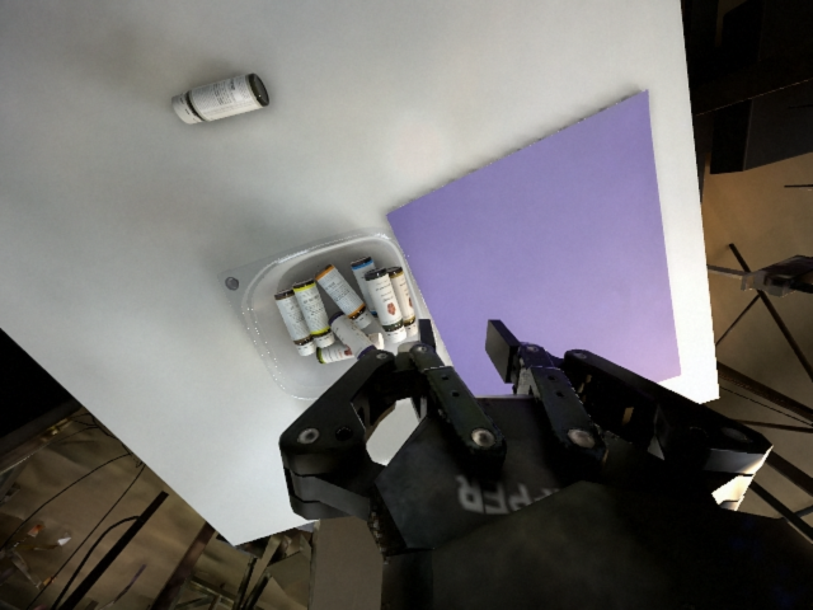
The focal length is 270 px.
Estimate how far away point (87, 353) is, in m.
0.35
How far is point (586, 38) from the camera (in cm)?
23.1
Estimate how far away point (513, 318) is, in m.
0.32
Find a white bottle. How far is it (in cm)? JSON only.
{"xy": [308, 301], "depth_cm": 29.2}
